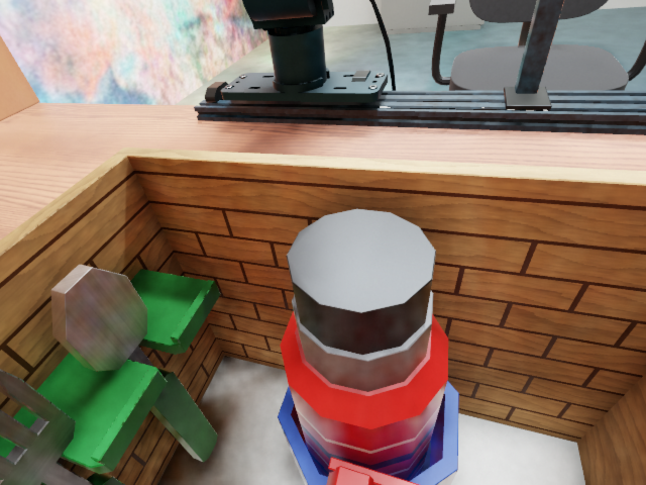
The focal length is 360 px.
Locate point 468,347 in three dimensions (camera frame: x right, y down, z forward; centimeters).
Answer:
(5.4, 3.9, 14.0)

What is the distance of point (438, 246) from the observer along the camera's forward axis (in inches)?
4.39

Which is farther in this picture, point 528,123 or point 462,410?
point 528,123

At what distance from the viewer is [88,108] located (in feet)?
1.914

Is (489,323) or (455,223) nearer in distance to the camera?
(455,223)

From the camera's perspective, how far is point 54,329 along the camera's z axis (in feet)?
0.280

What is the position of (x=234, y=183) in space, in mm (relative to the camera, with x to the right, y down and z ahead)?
(-29, -19, 116)

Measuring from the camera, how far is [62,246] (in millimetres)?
102

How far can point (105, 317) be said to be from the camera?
0.095 m

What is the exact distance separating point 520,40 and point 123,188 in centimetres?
170.4

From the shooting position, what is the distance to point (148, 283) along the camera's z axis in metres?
0.128

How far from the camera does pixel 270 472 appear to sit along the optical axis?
0.527 feet

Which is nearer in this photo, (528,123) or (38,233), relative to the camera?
(38,233)

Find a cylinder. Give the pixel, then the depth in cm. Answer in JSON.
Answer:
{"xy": [369, 257], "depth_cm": 8.0}

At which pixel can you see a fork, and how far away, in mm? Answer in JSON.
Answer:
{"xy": [35, 455], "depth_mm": 79}

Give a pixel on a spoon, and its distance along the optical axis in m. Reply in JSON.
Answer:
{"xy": [99, 342], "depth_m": 0.094}

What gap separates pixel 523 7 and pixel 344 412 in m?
1.629

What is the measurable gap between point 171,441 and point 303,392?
0.366 feet

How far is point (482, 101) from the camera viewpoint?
410 millimetres

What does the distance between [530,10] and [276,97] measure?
4.317ft
